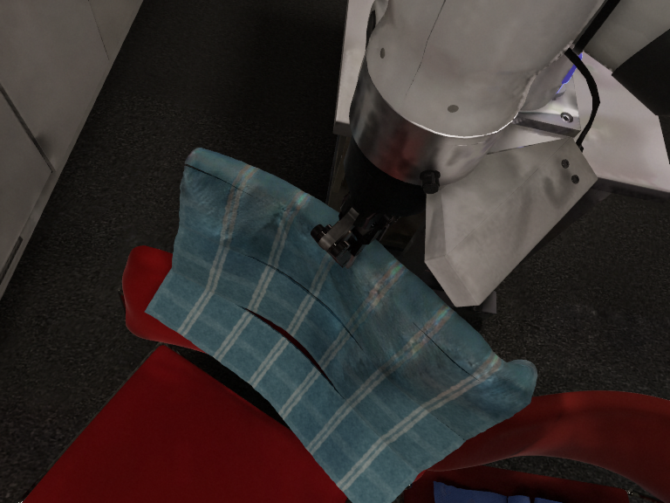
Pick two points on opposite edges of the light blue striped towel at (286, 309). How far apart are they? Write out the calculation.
True size ≈ 38.6 cm
Edges: (178, 224), (460, 447)
Size in the image = √((460 - 178)² + (447 - 224)²) = 360 px
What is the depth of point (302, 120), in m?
1.70
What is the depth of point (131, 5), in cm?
160.6
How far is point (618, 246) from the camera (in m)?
1.68
